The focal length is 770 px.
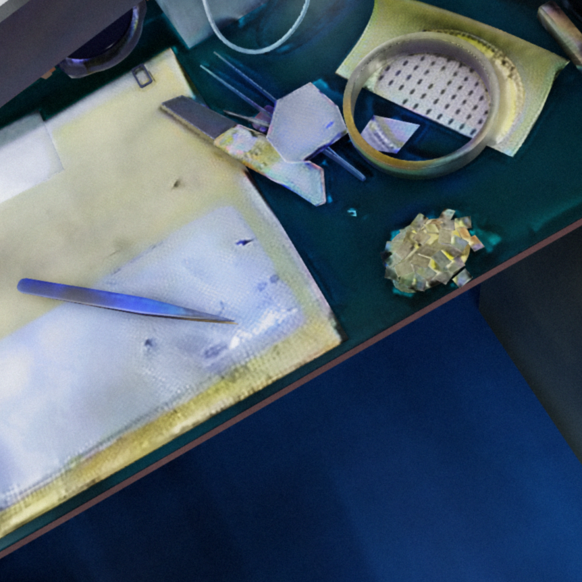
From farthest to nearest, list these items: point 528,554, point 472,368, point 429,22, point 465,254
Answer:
point 472,368
point 528,554
point 429,22
point 465,254

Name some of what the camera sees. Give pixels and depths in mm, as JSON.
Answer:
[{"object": "brown ring", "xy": [413, 44], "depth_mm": 455}, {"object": "blue tweezers", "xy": [148, 309], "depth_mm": 437}, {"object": "paper scrap", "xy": [387, 134], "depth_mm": 451}, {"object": "flat angular strip", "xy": [300, 183], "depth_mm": 448}, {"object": "small brownish rod", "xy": [563, 34], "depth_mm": 442}]

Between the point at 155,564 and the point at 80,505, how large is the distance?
71.3cm

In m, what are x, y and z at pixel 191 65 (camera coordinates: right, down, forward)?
(-0.064, -0.144, 0.498)

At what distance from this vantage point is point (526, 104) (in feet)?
1.440

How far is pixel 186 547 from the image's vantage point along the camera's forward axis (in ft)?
3.535

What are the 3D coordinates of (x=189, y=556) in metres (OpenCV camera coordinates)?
(-0.141, 0.369, 1.073)

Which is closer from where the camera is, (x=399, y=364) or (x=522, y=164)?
(x=522, y=164)

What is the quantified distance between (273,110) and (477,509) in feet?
2.385

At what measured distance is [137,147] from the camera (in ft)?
1.586

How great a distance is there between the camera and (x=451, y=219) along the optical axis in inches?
16.88

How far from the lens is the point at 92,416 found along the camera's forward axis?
0.433 meters

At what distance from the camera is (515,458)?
1.027 metres

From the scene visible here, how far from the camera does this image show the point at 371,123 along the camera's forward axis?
0.455 metres

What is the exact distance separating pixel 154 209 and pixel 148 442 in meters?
0.139

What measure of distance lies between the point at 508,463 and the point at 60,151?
75.9 cm

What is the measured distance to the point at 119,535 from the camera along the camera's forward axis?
110.2cm

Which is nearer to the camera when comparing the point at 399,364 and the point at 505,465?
the point at 505,465
